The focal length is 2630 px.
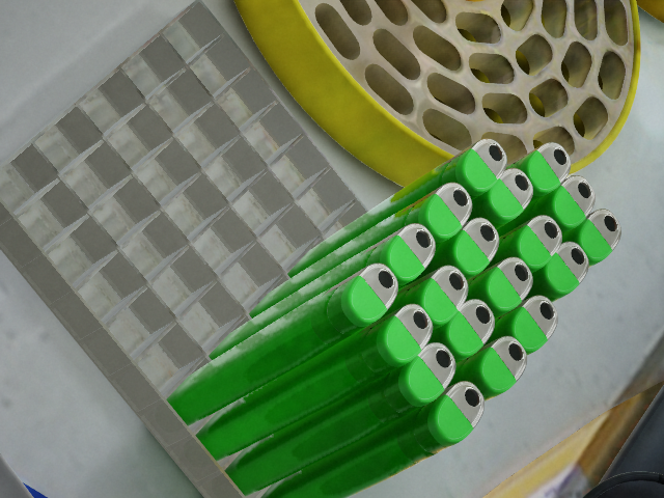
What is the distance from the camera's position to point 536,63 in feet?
2.70

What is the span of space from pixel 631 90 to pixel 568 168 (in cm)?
14.2

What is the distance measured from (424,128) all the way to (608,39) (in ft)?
0.33

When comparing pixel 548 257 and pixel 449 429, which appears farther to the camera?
pixel 548 257

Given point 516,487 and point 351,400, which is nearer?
point 351,400

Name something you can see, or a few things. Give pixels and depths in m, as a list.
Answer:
- green lighter (554, 163): 0.697 m
- light grey grid tray (171, 134): 0.712 m

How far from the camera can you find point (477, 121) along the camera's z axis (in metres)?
0.78

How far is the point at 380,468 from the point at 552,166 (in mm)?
101

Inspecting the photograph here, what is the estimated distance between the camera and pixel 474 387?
644mm

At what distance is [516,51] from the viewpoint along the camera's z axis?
0.83 m

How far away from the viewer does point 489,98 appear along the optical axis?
2.610 ft

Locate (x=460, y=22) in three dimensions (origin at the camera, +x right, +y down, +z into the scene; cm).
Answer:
(3.9, -6.9, 80.6)

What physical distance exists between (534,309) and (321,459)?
6.7cm

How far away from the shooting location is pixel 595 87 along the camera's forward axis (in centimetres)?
82.5

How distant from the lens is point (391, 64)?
0.78 m

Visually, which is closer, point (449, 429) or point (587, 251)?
point (449, 429)

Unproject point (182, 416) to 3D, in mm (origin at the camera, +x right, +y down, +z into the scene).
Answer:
(-38, 43, 675)

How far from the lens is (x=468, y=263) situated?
2.165 feet
